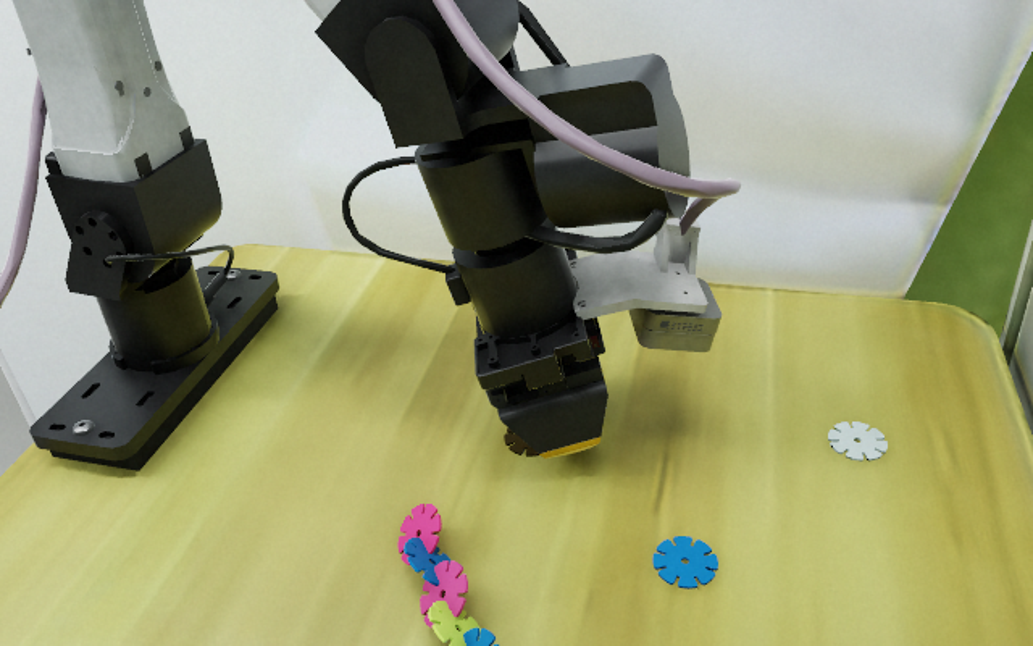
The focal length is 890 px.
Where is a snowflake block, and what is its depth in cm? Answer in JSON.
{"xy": [869, 440], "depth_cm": 52.2}
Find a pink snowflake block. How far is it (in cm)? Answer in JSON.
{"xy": [459, 587], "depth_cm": 42.7}
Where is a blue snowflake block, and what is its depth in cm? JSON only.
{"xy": [694, 553], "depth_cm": 46.0}
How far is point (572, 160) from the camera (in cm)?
39.4
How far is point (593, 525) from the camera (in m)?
0.482
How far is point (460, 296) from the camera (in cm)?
46.8
